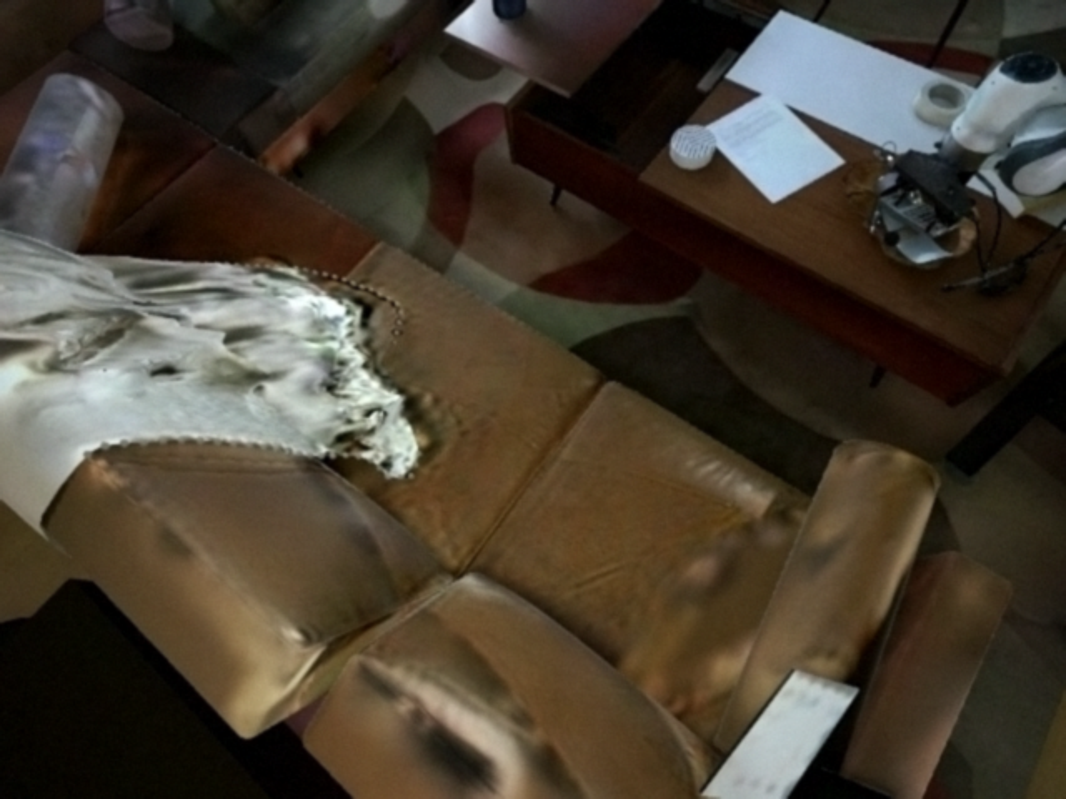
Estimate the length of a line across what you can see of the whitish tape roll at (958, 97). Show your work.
Real size ≈ 12.5 cm
Opposite edges: (929, 124), (952, 80)
Size in pixels = √((952 - 929)² + (124 - 80)²) = 50 px
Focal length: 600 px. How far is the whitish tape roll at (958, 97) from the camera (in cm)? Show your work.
Depth = focal length × real size / size in pixels = 600 × 12.5 / 50 = 150.0 cm
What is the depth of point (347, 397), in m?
1.22
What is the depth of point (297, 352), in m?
1.23
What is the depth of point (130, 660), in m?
0.81
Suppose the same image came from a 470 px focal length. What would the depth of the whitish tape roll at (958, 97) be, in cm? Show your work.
Depth = focal length × real size / size in pixels = 470 × 12.5 / 50 = 117.5 cm
